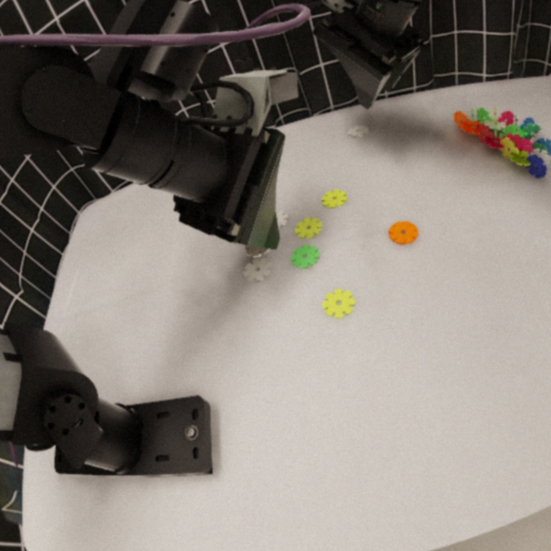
Let me know the depth of the multicolour toy assembly at (537, 148).
A) 23 centimetres
B) 36 centimetres
Answer:
B
Tell me the distance from the viewpoint to the spot at pixel (234, 326).
A) 4 centimetres
B) 37 centimetres
C) 9 centimetres
D) 18 centimetres
Answer:
B
What's the depth of the spot at pixel (161, 508) in this frame?
A) 28 centimetres
B) 51 centimetres
Answer:
A
Camera distance of the spot at pixel (321, 229)?
A) 69 centimetres
B) 41 centimetres
Answer:
B
How much is the distance from the spot at pixel (161, 508) to the multicolour toy assembly at (537, 148)?
A) 58 centimetres
B) 30 centimetres
C) 15 centimetres
Answer:
A
